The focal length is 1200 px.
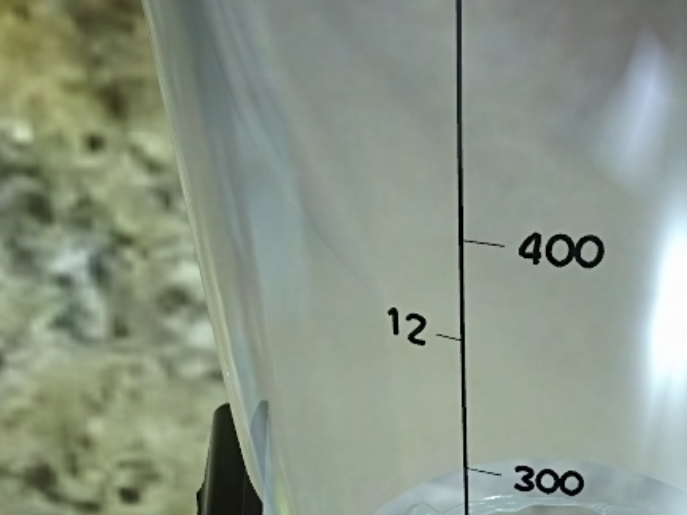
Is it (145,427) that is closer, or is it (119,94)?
(119,94)

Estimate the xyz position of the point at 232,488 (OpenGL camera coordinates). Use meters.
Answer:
(-0.012, -0.026, -0.134)

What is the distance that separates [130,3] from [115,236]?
0.128ft

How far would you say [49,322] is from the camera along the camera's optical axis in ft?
0.654

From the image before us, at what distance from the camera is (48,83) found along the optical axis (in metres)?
0.176

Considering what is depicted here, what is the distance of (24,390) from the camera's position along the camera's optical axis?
20.7cm

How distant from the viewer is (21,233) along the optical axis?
190mm

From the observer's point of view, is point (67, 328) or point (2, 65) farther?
point (67, 328)

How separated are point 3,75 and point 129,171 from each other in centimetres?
2.4

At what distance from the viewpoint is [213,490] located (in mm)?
134

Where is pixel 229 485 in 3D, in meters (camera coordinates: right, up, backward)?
(-0.013, -0.026, -0.134)

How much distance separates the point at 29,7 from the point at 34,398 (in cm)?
7.2

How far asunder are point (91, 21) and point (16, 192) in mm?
32

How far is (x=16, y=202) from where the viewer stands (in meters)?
0.187

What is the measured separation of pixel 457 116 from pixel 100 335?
135mm

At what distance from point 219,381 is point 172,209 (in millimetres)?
34

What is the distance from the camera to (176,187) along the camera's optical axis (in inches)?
7.28

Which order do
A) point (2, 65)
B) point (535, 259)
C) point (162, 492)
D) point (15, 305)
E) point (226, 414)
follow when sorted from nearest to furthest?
point (535, 259), point (226, 414), point (2, 65), point (15, 305), point (162, 492)

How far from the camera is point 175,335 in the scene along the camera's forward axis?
20.0 centimetres

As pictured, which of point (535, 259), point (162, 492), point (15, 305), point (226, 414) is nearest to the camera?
point (535, 259)

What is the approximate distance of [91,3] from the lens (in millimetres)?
170

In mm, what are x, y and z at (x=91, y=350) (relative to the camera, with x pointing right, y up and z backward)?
(-43, -16, -202)

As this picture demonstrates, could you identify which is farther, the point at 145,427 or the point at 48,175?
the point at 145,427
